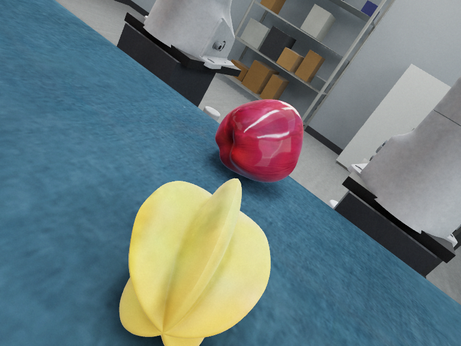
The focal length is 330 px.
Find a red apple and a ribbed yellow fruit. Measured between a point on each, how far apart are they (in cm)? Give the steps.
Red apple: pixel (259, 143), depth ≈ 28.8 cm
Ribbed yellow fruit: pixel (173, 248), depth ≈ 13.9 cm
Offset in the image plane ≈ 7.5 cm
Depth offset = 28.8 − 13.9 = 14.9 cm
Distance = √(offset in the image plane² + depth offset²) = √(7.5² + 14.9²) = 16.7 cm
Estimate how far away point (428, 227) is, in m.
0.46
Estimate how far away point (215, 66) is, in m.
0.65
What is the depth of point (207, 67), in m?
0.64
